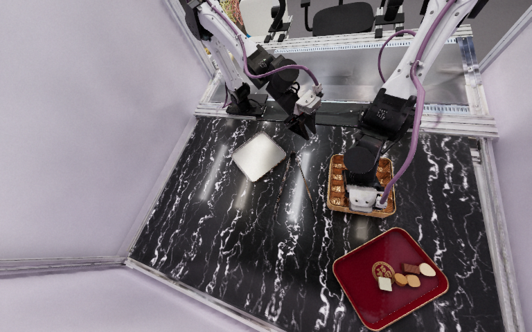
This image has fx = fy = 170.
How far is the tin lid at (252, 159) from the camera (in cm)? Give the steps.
Actual size ≈ 19.4 cm
Opposite edges: (240, 170), (275, 141)
Size in the image = √((275 − 240)² + (170 − 141)²) = 45 px
Depth = focal length × actual size ÷ size in the image = 170 × 19.4 ÷ 45 = 73.3 cm
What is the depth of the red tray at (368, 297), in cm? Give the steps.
Actual size ≈ 24.3 cm
Opposite edges: (349, 300), (427, 255)
Size in the image = √((427 − 349)² + (300 − 255)²) = 90 px
Depth = focal length × actual size ÷ size in the image = 170 × 24.3 ÷ 90 = 45.9 cm
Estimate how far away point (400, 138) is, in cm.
34.7
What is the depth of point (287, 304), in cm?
50.1
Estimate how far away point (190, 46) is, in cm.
89.6
